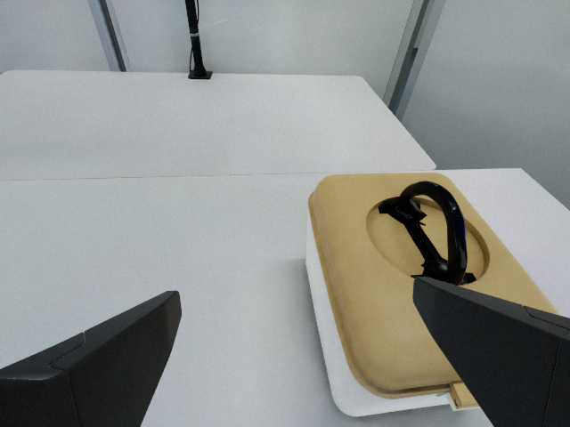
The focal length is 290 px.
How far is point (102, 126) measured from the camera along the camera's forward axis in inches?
28.49

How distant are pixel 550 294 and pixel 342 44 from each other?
95.4cm

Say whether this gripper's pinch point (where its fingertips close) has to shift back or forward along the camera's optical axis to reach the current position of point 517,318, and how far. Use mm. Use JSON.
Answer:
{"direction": "back", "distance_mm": 40}

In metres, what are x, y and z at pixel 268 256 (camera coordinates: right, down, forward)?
(-0.026, 0.069, 0.468)

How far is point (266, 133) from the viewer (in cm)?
74.4

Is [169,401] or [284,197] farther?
[284,197]

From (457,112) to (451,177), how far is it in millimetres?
606

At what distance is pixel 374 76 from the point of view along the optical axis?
1131 millimetres

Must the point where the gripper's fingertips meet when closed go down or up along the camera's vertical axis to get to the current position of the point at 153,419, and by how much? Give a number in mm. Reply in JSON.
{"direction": "down", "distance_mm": 187}

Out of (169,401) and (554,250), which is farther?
(554,250)

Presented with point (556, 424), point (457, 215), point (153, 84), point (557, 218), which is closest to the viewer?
point (556, 424)

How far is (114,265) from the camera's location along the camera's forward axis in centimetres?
44.0

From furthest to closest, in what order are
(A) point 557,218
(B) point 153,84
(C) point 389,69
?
(C) point 389,69 > (B) point 153,84 > (A) point 557,218

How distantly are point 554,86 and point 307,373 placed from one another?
1116 millimetres

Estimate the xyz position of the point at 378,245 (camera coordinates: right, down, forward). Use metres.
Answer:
(0.089, 0.031, 0.279)

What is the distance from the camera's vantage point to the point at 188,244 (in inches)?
18.77

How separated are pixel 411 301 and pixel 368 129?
0.649 m

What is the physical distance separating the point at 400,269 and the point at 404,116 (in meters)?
1.159

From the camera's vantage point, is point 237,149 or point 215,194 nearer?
point 215,194

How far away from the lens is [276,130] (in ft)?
2.495

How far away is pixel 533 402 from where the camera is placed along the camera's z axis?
2.58 inches

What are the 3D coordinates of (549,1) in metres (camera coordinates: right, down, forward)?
(0.734, -0.589, 0.809)

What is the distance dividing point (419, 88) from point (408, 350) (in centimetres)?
119.7

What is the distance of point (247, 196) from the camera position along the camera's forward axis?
568 millimetres

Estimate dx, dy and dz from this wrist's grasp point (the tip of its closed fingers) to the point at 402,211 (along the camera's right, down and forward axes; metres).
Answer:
(0.119, -0.034, 0.201)

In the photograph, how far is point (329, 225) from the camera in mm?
300

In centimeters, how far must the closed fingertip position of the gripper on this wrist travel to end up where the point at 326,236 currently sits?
19.6
